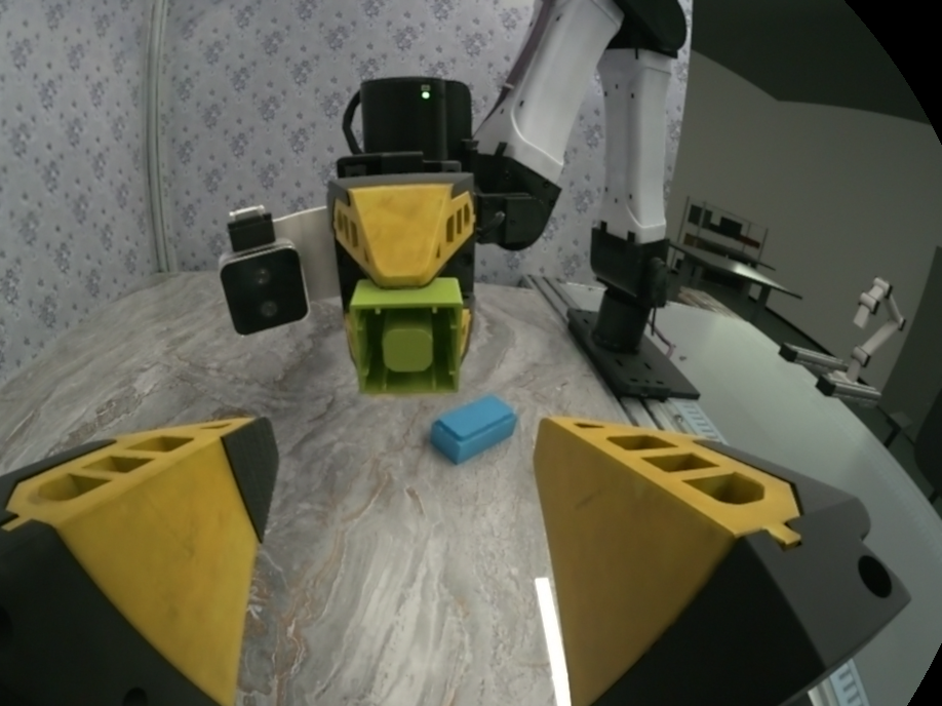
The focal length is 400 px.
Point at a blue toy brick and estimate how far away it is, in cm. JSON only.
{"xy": [461, 439], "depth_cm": 27.7}
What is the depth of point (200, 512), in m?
0.058
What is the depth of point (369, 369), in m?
0.137
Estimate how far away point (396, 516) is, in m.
0.243
